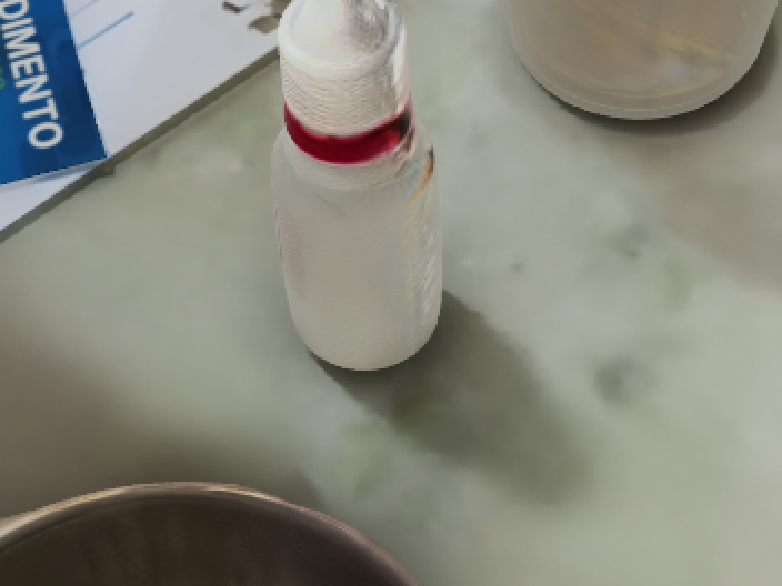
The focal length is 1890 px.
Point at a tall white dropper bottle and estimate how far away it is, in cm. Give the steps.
Location: (332, 247)
Edge pixels: (280, 252), (441, 235)
Size in the image = sqrt((441 - 280)^2 + (252 - 235)^2) = 162 px
Real size: about 2.6 cm
Depth = focal length * real size / size in the image = 1890 * 2.6 / 162 = 30.3 cm
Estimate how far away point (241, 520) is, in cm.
27.5
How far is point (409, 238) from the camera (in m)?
0.291
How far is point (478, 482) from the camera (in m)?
0.305
